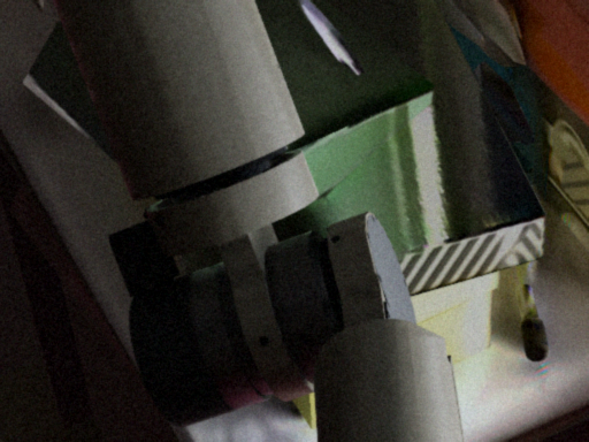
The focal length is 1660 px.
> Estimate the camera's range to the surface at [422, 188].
Maybe 1064 millimeters.
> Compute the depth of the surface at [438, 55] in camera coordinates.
1148 millimeters or so.
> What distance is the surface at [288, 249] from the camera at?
The depth is 863 millimeters.
